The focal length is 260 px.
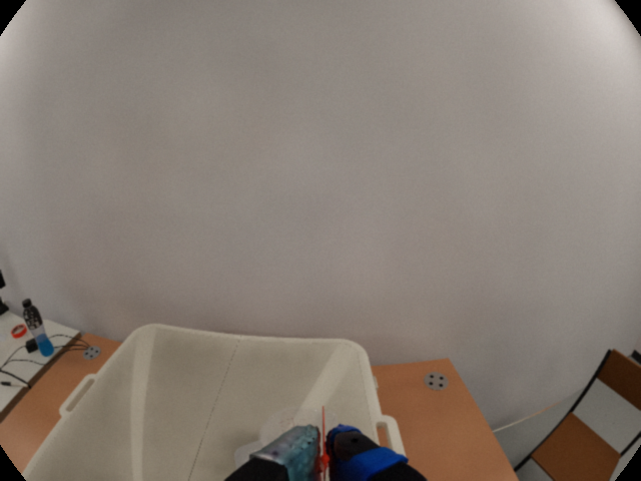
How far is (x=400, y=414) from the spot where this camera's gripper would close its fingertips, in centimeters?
65.8

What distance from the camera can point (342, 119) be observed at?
1.846 feet

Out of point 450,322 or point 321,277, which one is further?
point 450,322

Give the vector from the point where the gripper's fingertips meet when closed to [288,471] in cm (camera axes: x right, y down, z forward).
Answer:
(-0.7, -1.3, -3.2)

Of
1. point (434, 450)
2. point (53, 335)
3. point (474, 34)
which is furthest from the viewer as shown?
point (53, 335)

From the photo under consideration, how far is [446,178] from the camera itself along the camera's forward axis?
607 mm

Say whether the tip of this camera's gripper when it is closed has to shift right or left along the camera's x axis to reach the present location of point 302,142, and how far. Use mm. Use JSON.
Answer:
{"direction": "left", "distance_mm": 42}

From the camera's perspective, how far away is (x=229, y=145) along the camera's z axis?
572mm

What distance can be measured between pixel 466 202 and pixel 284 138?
497mm

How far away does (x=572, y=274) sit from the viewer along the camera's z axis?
717 mm

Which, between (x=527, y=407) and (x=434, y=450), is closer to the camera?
(x=434, y=450)

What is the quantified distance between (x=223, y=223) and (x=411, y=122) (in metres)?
0.527

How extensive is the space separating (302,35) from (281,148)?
296mm

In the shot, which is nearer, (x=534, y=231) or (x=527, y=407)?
(x=534, y=231)

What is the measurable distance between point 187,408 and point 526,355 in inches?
49.25

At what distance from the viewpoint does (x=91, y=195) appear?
584 mm

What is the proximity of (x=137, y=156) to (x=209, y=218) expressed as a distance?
28.1cm

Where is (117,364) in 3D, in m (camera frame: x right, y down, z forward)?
(-0.409, 0.249, 0.375)

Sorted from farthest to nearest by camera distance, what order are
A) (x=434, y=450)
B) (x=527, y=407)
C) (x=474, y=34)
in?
(x=527, y=407) → (x=474, y=34) → (x=434, y=450)

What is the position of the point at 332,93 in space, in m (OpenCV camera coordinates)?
(0.027, -0.341, 0.544)

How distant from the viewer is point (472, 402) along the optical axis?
557 millimetres

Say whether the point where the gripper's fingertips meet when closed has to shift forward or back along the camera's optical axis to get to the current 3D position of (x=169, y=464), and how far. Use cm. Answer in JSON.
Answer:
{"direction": "forward", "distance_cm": 15.0}

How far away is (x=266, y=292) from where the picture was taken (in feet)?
2.244

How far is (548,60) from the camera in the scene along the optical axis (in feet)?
1.592

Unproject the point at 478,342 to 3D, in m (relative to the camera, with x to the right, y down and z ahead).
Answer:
(0.566, 0.365, 0.773)

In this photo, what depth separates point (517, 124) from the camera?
0.560 metres

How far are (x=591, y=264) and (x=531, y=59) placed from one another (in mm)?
891
